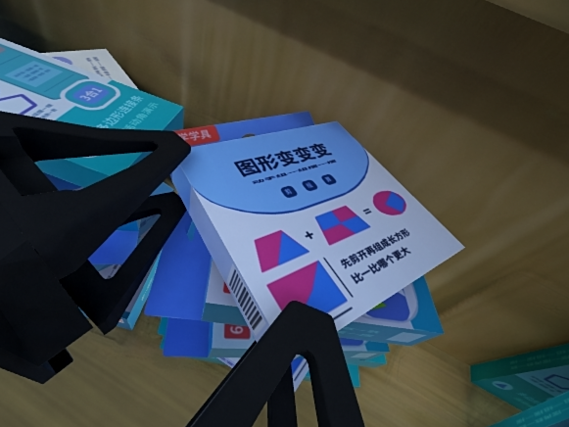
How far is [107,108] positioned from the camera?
0.551 ft

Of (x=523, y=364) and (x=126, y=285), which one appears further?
(x=523, y=364)

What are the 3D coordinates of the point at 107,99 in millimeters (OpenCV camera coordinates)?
(-114, -73, 173)

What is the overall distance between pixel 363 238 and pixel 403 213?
35 mm

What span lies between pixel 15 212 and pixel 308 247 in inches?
3.98

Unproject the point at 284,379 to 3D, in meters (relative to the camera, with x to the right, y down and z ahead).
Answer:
(0.000, 0.068, 0.115)

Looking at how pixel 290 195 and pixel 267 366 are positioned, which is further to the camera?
pixel 290 195

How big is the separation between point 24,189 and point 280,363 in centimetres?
9.2

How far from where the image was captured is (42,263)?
69 mm

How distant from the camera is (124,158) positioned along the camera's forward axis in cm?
14.8

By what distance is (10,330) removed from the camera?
0.258 ft

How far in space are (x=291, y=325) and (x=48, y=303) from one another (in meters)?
0.078

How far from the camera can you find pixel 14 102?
0.488ft

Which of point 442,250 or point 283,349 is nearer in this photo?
point 283,349

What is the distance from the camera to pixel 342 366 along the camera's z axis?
0.079 meters

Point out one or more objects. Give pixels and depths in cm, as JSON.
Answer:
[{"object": "blue white box", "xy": [275, 213], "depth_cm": 13.2}]

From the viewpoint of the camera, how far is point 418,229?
0.508 feet

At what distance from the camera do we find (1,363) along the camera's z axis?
0.271 ft
